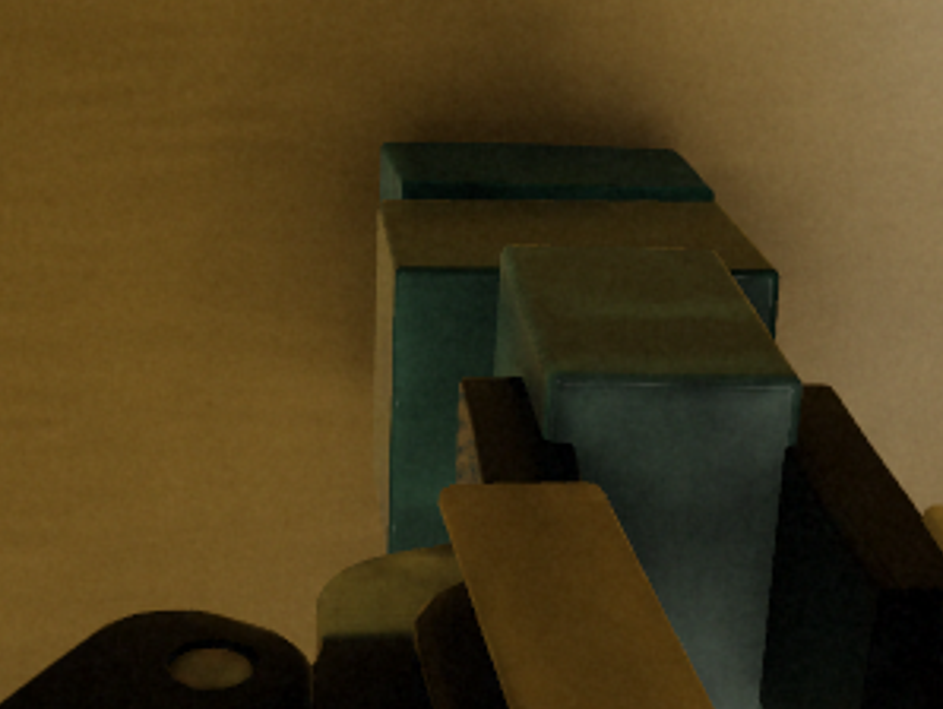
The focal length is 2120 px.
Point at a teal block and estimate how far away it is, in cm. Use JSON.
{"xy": [669, 172], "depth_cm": 23.7}
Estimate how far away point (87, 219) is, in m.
0.254
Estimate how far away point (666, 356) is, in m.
0.159
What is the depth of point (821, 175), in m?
0.254
